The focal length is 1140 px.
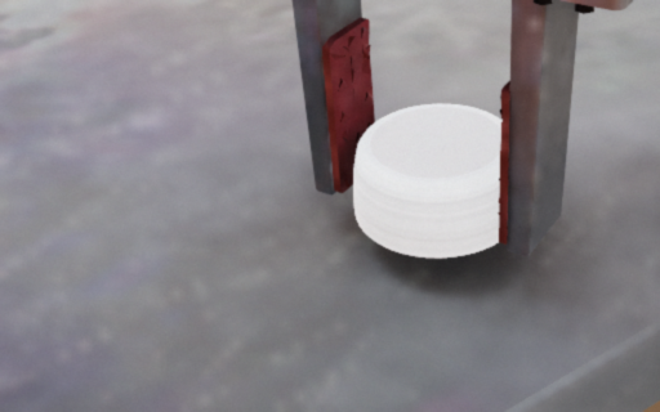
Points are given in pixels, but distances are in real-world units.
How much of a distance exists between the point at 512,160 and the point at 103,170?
127 millimetres

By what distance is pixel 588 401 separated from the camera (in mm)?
245

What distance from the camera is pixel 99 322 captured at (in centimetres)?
26.3

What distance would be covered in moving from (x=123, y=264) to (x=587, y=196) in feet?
0.387

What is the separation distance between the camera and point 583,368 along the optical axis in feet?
0.788

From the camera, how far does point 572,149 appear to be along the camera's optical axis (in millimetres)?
309

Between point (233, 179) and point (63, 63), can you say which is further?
point (63, 63)

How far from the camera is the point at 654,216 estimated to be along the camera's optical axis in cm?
28.2

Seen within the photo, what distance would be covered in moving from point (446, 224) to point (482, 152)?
0.063 ft

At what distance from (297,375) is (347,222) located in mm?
56

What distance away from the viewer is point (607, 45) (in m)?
0.356

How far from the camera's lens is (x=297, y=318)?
26.0cm

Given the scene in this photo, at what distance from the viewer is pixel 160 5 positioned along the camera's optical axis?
0.403 metres

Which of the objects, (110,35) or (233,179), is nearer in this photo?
(233,179)

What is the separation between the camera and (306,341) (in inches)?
9.96

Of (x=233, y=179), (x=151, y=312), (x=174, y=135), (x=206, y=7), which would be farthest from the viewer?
(x=206, y=7)

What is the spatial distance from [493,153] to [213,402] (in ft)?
0.272

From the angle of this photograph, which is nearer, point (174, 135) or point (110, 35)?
point (174, 135)

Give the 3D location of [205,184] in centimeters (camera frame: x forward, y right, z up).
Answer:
(30.7, -3.3, 0.6)

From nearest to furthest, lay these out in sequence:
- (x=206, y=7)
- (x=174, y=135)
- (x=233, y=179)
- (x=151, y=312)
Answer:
(x=151, y=312), (x=233, y=179), (x=174, y=135), (x=206, y=7)

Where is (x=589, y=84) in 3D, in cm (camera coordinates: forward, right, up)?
(33.7, 7.7, 3.6)

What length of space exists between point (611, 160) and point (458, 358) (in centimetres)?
8.8

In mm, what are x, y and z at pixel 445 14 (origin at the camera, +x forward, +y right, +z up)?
(382, 39, 64)
